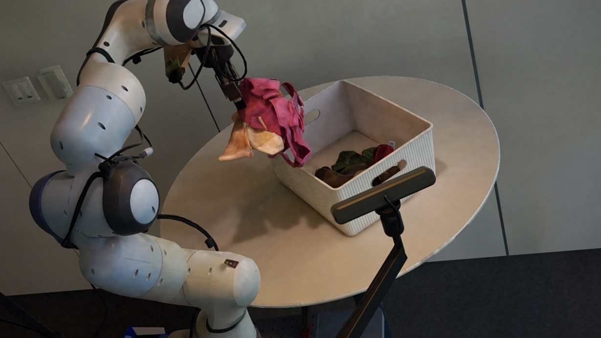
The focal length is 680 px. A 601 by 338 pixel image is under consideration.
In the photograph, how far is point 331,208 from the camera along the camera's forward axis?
109.4 cm

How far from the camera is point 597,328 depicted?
242.4 cm

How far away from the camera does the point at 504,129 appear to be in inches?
95.32

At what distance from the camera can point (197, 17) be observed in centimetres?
127.3

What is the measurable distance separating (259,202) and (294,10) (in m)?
0.800

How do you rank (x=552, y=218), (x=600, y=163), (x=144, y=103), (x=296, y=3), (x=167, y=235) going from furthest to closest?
(x=552, y=218) > (x=600, y=163) > (x=296, y=3) > (x=167, y=235) > (x=144, y=103)

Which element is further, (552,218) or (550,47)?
(552,218)

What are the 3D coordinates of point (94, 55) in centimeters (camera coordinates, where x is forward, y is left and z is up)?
(120.4, 36.2, 19.9)

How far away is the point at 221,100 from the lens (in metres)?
2.558

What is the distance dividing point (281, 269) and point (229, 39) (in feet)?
1.840

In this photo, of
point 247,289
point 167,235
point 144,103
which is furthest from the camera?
point 167,235

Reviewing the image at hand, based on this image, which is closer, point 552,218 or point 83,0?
point 83,0

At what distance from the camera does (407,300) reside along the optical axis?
9.147 feet

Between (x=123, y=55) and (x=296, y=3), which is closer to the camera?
(x=123, y=55)

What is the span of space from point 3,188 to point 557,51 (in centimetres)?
239.4

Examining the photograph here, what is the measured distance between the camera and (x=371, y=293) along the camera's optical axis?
110.2 cm

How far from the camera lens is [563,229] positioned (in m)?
2.667

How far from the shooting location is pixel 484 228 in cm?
273.6

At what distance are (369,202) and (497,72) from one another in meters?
1.381

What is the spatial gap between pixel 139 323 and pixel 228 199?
1.585 meters

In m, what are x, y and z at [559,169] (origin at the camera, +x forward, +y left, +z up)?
(2.488, -0.948, 0.000)

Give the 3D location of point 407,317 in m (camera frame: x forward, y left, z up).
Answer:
(2.718, -0.426, -0.594)

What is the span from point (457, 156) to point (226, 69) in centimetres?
62.1
